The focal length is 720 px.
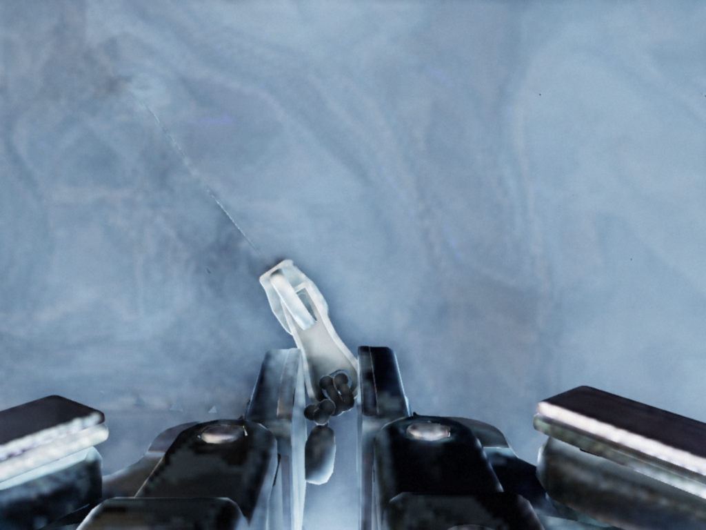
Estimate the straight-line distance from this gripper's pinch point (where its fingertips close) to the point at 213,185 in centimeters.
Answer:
4.4

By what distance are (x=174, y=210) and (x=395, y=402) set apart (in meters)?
0.06

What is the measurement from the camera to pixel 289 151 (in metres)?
0.13

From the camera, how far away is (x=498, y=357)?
5.31 inches

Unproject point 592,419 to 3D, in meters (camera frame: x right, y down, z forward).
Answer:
(0.024, 0.015, 0.071)

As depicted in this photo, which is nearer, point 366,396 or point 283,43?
point 366,396

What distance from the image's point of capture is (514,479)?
8.1 cm

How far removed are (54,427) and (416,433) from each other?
0.04 meters

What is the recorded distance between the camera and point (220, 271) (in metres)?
0.14

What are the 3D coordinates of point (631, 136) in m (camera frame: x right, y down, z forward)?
(0.050, -0.023, 0.130)

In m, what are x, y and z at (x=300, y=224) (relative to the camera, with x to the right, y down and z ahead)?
(-0.010, -0.007, 0.134)

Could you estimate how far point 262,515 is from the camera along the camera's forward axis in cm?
7.0

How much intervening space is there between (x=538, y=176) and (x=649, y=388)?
0.04m

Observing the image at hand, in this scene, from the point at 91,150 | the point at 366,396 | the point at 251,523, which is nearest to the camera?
the point at 251,523

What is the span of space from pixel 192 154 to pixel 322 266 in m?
0.03

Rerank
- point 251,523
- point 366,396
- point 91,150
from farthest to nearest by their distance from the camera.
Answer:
point 91,150 > point 366,396 > point 251,523

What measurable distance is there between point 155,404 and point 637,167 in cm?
10.1

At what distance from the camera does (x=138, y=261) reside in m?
0.14

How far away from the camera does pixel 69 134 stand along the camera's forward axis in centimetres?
12.9

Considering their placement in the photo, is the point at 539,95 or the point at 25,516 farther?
the point at 539,95

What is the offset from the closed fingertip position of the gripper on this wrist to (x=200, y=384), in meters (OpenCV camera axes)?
(-0.027, -0.001, 0.017)

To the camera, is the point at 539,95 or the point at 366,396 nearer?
the point at 366,396

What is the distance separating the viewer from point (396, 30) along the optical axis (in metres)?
0.13

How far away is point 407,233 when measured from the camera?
0.451ft

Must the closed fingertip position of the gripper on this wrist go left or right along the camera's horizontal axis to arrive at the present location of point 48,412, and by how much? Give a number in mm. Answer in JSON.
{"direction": "left", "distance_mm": 29}

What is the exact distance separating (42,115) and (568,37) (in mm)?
94
